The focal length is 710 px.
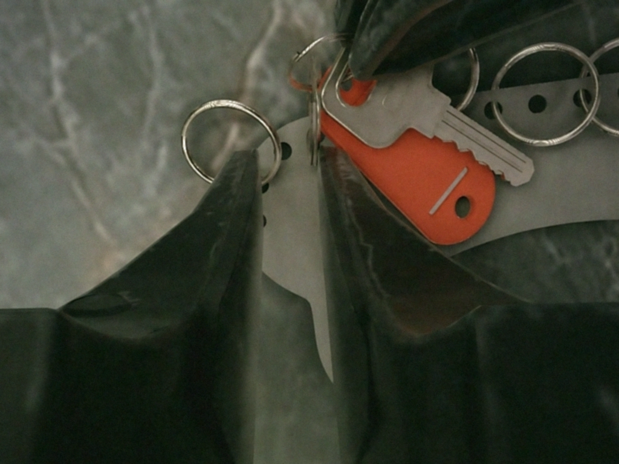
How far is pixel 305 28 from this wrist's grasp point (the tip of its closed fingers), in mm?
34

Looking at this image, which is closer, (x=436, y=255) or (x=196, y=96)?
(x=436, y=255)

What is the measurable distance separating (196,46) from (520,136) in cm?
7.5

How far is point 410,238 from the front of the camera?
97 millimetres

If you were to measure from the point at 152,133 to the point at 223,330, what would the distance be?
0.307 feet

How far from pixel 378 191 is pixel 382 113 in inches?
0.92

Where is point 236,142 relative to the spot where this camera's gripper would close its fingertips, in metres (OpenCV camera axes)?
(-0.013, -0.003, 0.022)

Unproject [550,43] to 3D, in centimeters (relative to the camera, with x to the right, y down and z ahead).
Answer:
(5.3, -4.1, 15.6)

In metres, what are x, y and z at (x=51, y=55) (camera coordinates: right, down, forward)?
(-0.059, -0.040, 0.162)

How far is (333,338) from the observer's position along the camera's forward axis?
0.124m

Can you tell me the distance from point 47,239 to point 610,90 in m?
0.135

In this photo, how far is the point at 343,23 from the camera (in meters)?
0.130

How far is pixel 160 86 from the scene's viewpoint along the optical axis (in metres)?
0.163

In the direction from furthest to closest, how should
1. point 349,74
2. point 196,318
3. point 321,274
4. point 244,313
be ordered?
point 321,274, point 349,74, point 244,313, point 196,318

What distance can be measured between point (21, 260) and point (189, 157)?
0.162 ft

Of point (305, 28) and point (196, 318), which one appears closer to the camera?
point (196, 318)

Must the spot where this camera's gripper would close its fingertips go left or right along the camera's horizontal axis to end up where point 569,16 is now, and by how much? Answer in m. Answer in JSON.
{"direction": "right", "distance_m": 0.063}

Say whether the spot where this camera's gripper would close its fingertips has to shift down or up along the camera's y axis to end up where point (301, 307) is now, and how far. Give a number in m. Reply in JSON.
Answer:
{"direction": "down", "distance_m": 0.036}

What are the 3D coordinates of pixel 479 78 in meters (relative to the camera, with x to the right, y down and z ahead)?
(0.039, -0.035, 0.162)

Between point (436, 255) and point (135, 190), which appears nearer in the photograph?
point (436, 255)

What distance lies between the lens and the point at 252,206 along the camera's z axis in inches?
4.51

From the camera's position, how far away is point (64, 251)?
0.170 metres

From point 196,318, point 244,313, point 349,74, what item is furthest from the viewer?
point 349,74

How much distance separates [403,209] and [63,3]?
0.294 feet

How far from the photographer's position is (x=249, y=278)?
0.372 ft

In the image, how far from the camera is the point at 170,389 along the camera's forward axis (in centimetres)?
6.0

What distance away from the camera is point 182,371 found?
0.216 feet
